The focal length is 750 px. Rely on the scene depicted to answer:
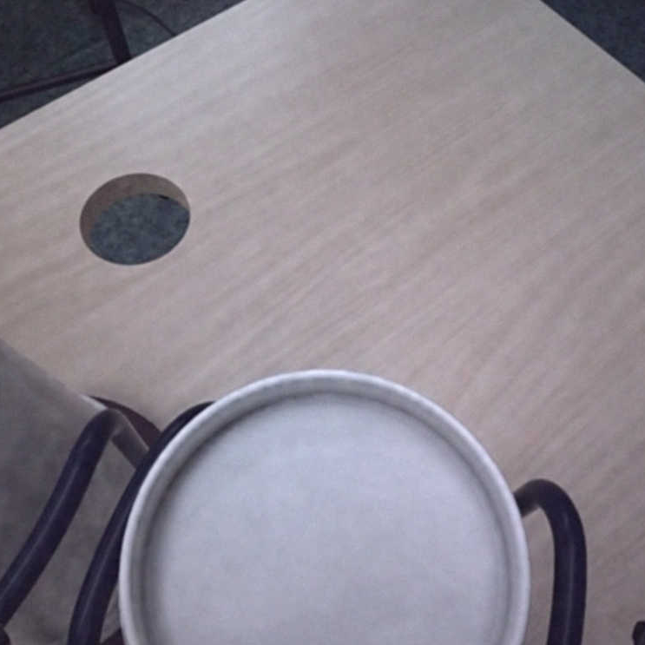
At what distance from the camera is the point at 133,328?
320mm

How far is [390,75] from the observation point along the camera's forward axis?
0.38 metres

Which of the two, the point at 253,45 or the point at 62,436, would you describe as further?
the point at 253,45

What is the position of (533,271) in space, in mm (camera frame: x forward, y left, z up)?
(333, -94, 23)

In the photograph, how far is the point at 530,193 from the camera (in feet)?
1.16

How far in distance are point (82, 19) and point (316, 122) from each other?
109.4 cm

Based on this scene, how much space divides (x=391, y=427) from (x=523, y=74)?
1.027 ft

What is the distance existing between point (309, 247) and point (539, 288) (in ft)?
0.34

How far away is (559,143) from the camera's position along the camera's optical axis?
0.36 metres

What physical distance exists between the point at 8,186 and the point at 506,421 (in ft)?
0.82

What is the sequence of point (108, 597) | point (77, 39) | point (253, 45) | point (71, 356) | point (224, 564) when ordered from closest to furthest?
point (224, 564) < point (108, 597) < point (71, 356) < point (253, 45) < point (77, 39)

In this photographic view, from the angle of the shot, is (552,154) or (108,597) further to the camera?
(552,154)

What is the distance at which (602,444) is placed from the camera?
0.30m

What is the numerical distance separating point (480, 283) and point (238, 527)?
0.23m

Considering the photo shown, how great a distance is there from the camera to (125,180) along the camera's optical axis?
36.0 centimetres

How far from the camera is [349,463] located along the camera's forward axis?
0.12 meters

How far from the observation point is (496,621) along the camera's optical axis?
10.9 cm

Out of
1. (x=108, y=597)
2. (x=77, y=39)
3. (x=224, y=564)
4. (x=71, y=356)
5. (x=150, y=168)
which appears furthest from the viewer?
(x=77, y=39)

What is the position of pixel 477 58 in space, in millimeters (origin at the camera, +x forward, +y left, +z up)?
(390, -80, 137)

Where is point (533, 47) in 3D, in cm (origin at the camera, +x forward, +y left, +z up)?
(39.3, -11.1, 14.4)

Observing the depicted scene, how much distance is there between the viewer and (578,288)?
32.9 centimetres

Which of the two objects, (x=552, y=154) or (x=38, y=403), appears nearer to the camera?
(x=38, y=403)

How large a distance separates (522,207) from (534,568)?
0.16 meters
